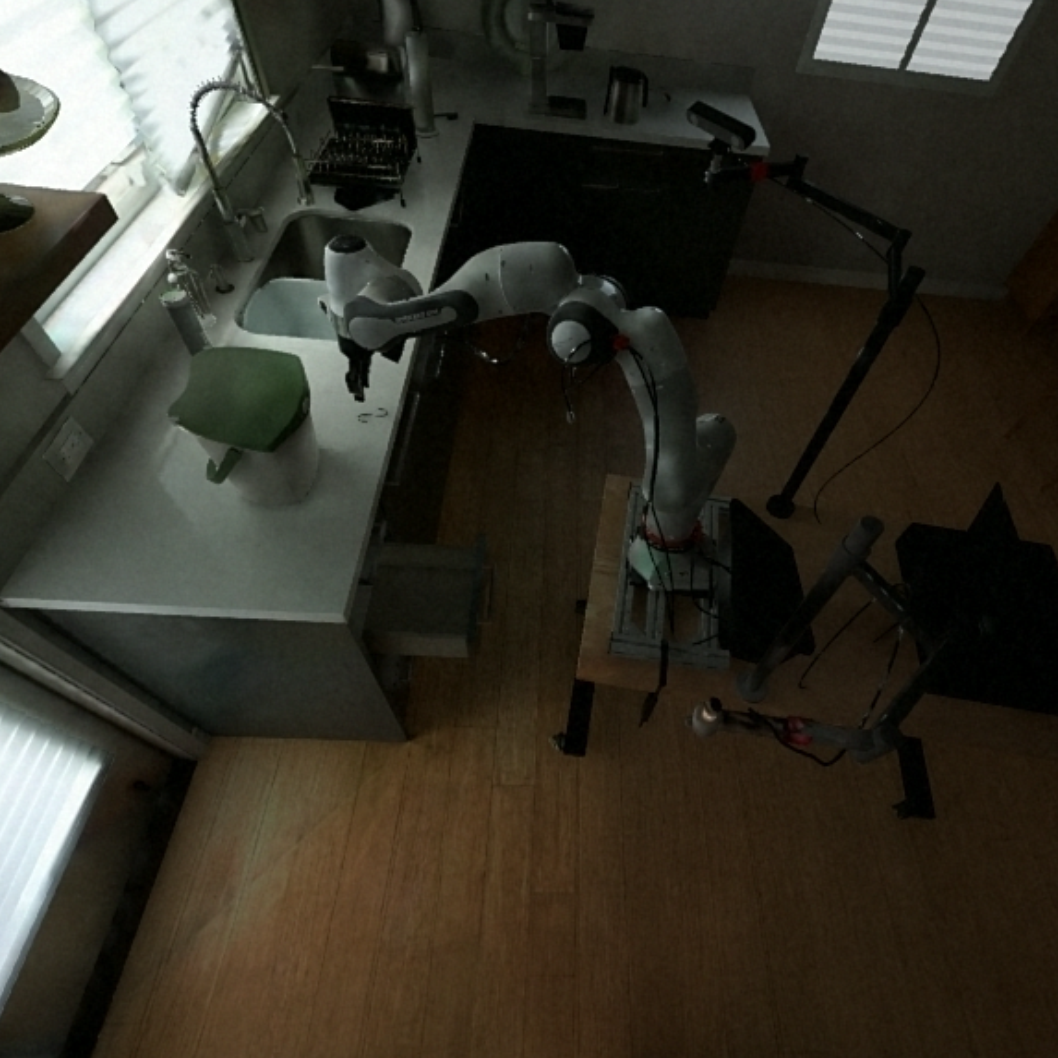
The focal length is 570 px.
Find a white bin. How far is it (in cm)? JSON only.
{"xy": [253, 396], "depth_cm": 108.8}
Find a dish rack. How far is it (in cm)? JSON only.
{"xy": [375, 133], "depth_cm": 208.3}
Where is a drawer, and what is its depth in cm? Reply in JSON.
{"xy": [440, 615], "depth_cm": 147.1}
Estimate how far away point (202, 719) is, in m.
1.686
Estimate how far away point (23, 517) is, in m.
1.101
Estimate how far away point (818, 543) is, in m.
1.526
